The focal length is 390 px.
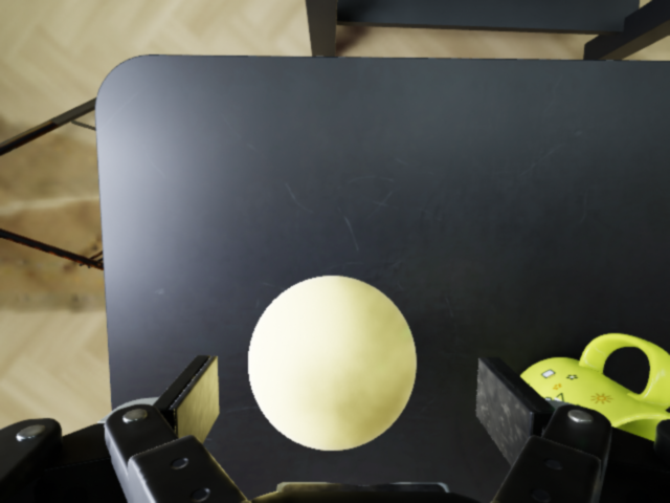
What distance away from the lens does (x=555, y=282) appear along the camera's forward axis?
323 millimetres

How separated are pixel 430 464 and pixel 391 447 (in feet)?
0.12

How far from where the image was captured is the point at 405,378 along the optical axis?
0.15 meters

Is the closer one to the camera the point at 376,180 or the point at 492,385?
the point at 492,385

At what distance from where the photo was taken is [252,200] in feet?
1.03

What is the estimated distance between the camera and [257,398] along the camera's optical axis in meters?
0.16

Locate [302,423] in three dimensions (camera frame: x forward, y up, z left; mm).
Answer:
(145, -64, 12)

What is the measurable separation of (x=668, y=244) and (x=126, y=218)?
1.451 ft

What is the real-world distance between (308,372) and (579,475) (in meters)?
0.09

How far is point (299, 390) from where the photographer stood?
14.2 centimetres

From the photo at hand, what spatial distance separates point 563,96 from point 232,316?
1.044 feet

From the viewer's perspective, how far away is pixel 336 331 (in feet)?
0.47

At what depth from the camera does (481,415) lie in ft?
0.42

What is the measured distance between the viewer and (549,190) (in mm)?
315

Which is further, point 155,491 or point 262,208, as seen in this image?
point 262,208

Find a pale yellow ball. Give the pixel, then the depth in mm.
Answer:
[304, 349], 143 mm

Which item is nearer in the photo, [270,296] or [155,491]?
[155,491]

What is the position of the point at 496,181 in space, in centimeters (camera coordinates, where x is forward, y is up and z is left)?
(31.4, 5.6, -13.0)
